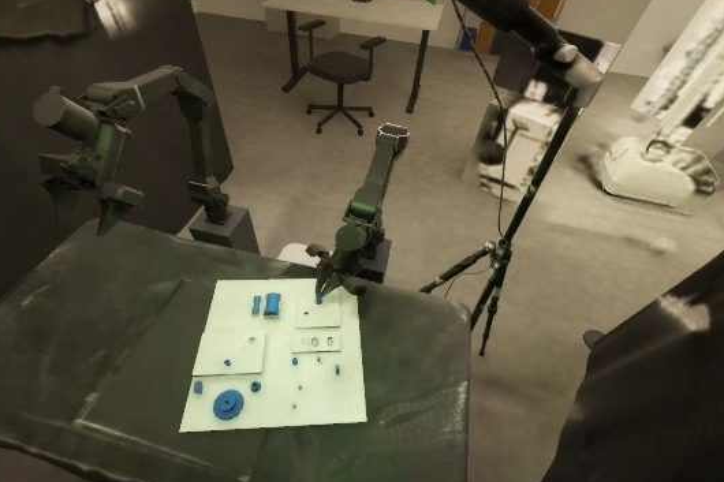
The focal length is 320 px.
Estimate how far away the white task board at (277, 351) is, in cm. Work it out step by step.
Real span ≈ 38.1 cm
Edges: (196, 356), (360, 347)
Apparent span = √((360 − 196)² + (356 − 347)²) = 164 px
Depth = focal length × real span / apparent span = 320 × 38.1 / 164 = 74.3 cm
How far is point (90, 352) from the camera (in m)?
0.752
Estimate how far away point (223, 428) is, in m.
0.662
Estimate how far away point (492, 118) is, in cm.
209.4
